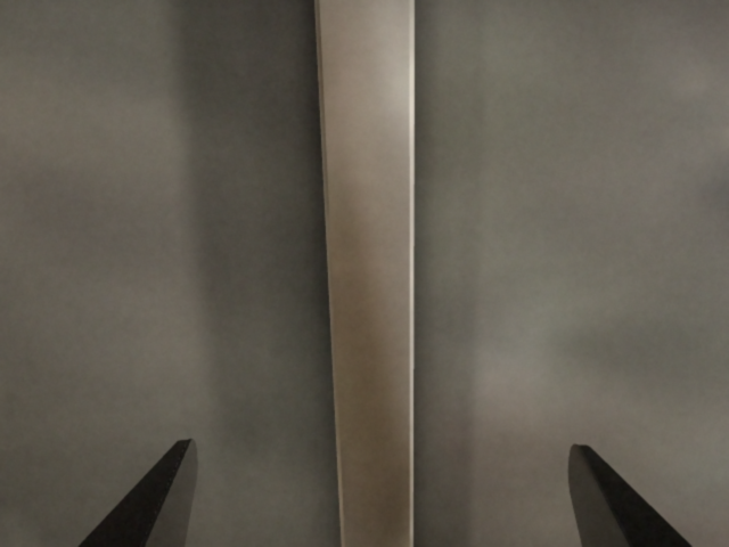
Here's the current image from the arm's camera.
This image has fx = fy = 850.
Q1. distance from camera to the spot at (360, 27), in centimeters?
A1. around 11.5 cm

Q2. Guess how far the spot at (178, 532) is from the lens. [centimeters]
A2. around 10.1 cm

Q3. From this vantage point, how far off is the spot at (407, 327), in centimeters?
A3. around 13.6 cm

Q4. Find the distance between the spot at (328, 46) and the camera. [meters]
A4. around 0.116 m

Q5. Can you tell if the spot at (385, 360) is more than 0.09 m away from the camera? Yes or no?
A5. yes

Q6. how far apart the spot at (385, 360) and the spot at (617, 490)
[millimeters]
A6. around 50 mm

